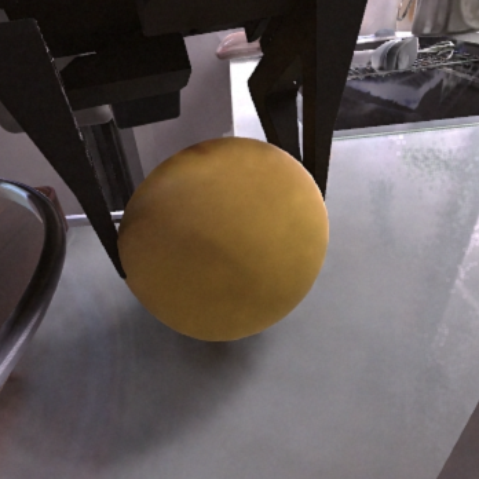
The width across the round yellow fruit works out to seven centimetres.
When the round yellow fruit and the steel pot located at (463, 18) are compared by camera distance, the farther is the steel pot.
